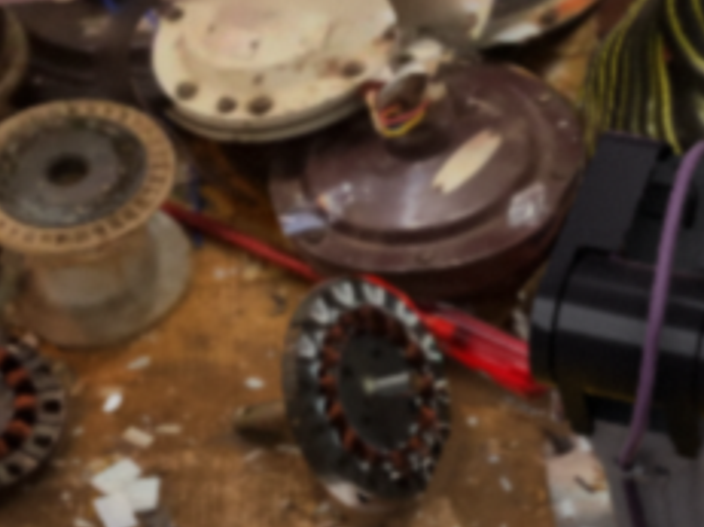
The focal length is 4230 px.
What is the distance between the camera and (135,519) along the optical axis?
7.922ft

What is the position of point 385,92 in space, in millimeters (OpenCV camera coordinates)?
(20, -101, 2503)

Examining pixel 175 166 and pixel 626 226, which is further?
pixel 175 166

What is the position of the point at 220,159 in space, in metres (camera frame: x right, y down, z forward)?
(-0.079, -0.062, 2.545)

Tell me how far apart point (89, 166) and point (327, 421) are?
9.96 inches

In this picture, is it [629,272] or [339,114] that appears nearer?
[629,272]

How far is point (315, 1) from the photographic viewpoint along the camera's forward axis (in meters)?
2.57

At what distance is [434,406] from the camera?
241.7 centimetres

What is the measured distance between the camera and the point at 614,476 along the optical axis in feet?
6.41

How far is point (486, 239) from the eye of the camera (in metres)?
2.46

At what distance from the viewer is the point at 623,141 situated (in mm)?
1926

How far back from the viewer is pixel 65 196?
8.158 feet

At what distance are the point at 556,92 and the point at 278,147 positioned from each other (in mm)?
173

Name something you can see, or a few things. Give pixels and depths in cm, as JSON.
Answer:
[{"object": "tan flanged spool", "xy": [50, 211], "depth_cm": 247.9}, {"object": "white motor housing", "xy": [266, 22], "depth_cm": 255.3}, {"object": "brown motor housing", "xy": [416, 166], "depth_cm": 249.9}]

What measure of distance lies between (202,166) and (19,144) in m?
0.12

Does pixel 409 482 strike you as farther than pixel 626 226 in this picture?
Yes

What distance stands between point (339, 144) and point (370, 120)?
0.081ft

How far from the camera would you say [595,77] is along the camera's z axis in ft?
8.51
